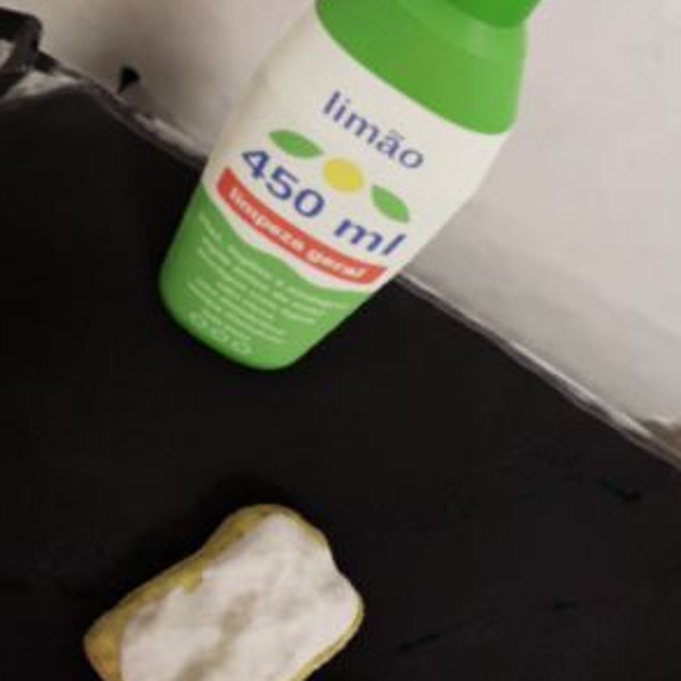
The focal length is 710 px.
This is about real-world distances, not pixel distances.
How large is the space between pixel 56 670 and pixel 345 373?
6.79 inches

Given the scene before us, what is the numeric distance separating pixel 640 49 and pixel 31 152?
28.2 cm

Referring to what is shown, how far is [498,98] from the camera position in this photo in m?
0.156

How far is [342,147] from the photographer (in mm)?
174

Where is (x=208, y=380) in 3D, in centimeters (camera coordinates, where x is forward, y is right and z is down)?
(28.8, -5.4, 1.6)

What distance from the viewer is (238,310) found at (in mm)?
256

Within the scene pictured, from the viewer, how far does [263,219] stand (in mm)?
209

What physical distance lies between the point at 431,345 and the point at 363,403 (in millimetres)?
50

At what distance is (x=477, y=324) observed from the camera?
36.1cm

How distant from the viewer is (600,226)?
387 mm

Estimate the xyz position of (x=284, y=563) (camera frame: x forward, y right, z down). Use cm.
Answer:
(24.6, -1.8, 8.0)

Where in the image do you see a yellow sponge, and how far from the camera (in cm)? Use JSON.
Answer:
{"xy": [224, 603], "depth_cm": 23.4}

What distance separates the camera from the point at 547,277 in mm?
437

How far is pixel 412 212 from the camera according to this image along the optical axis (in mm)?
188
